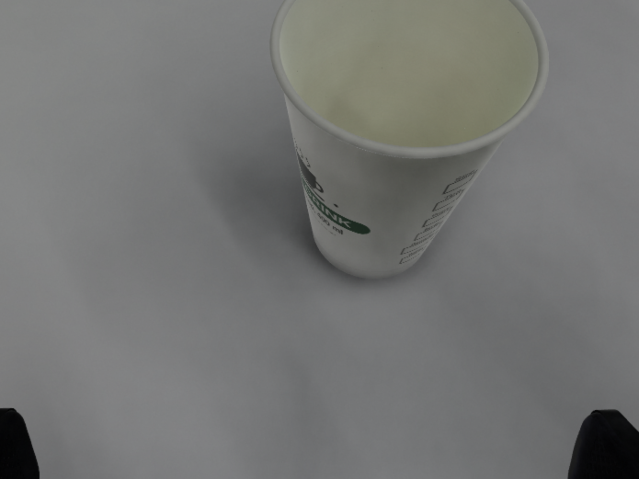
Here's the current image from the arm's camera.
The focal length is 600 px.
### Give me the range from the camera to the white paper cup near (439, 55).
9.2 in

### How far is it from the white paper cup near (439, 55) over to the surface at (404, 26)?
0.7 in

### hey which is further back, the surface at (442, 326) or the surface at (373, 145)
the surface at (442, 326)

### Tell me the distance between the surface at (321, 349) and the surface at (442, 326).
2.2 in

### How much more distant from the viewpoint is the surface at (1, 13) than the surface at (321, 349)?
3.7 in

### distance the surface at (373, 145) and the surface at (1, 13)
11.7 in

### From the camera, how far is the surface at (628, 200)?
11.9 in

